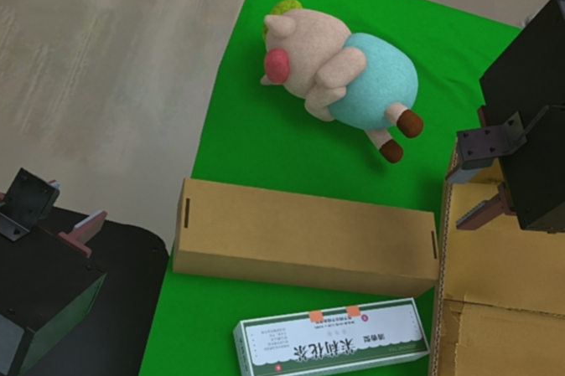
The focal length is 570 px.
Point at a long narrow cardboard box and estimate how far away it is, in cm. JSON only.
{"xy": [324, 240], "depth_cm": 56.5}
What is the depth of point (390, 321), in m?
0.572
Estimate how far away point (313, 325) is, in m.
0.552
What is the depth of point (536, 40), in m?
0.411
